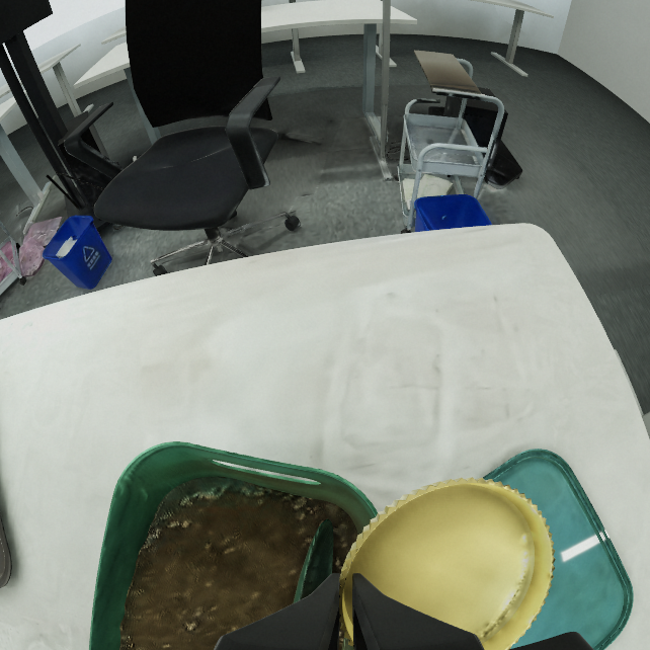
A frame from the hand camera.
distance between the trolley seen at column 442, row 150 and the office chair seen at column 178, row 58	98 cm
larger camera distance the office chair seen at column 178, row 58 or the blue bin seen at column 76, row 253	the blue bin
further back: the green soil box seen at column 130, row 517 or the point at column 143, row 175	the point at column 143, row 175
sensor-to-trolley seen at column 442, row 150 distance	123 cm
